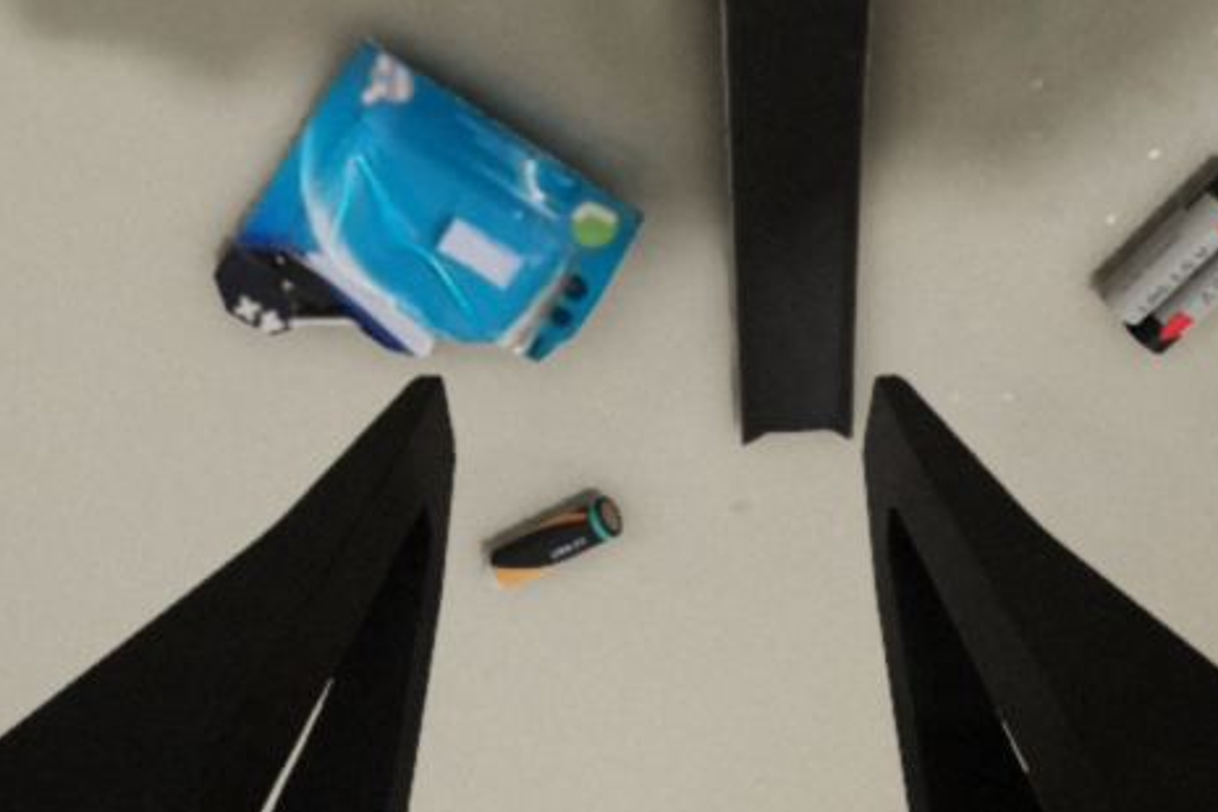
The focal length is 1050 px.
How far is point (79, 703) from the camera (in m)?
0.070
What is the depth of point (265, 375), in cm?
32.1
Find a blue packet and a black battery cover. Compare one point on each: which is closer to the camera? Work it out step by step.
Blue packet: pixel (540, 242), depth ~ 27.5 cm
Black battery cover: pixel (771, 30), depth ~ 24.3 cm
Comparison: 24.3 < 27.5
Answer: black battery cover
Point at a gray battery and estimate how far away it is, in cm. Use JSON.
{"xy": [1208, 205], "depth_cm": 27.6}
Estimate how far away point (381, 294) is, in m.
0.290
